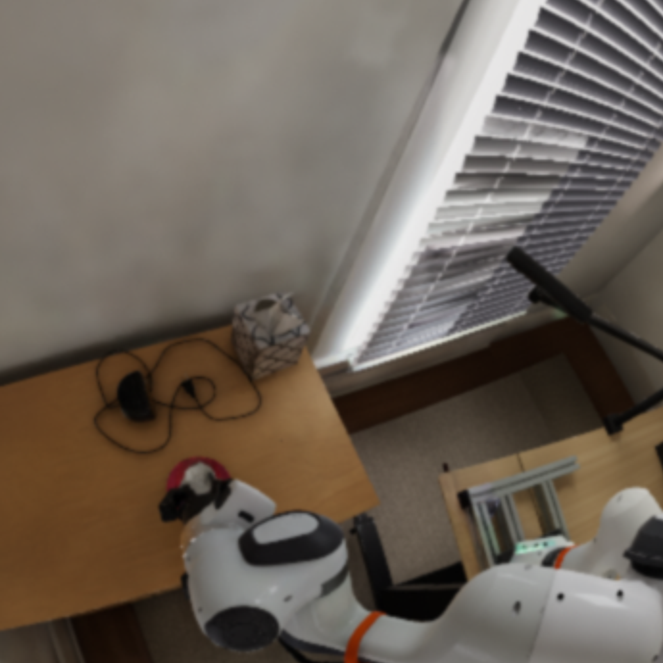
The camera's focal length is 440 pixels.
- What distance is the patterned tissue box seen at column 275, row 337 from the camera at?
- Somewhere near 822 mm.
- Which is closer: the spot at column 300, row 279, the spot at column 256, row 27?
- the spot at column 256, row 27
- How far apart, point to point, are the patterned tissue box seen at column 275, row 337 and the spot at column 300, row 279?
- About 229 mm, straight-line.
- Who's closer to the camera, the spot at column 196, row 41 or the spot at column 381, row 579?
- Looks like the spot at column 196, row 41.
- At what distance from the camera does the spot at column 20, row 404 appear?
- 720 mm from the camera.
